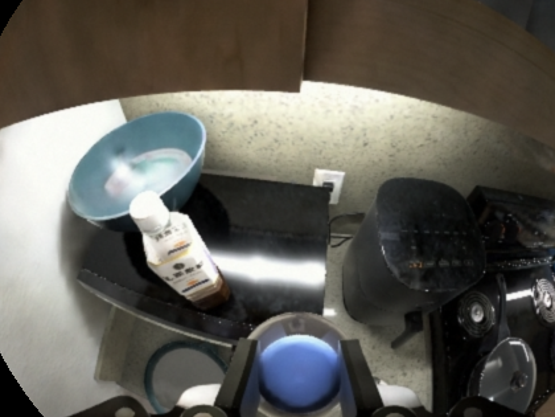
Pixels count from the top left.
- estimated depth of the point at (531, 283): 0.466 m
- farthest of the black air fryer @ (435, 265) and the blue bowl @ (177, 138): the blue bowl
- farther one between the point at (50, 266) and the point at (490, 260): the point at (490, 260)
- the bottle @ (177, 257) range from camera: 0.204 m
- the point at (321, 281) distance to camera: 0.353 m
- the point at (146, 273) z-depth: 0.361 m
